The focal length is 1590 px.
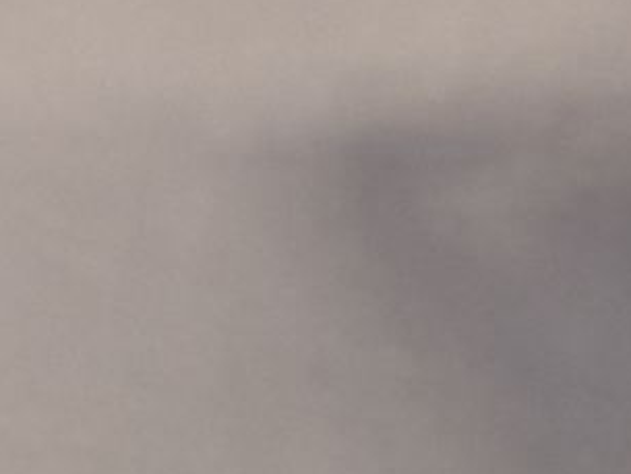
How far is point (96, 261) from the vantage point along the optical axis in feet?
0.585

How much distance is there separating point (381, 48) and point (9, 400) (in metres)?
0.071

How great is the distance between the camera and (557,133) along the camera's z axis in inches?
6.55

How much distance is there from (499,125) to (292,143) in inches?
0.85

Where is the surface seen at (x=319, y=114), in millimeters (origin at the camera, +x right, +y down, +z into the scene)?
(0, -13, 163)

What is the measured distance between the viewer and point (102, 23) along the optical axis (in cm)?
15.3

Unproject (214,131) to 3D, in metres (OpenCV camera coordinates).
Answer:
(-0.010, -0.011, 0.164)

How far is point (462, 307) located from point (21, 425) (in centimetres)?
5.8

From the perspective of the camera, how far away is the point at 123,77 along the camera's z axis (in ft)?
0.519

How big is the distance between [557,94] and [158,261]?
48 millimetres

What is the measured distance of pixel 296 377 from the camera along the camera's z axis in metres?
0.195

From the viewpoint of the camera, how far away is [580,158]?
0.169 meters

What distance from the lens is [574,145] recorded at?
168mm

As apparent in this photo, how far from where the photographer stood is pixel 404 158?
0.168 m

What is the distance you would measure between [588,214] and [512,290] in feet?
0.048

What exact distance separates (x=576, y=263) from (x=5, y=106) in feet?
0.219

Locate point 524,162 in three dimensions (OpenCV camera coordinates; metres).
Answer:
(0.022, -0.008, 0.169)

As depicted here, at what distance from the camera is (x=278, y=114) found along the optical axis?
0.163 metres
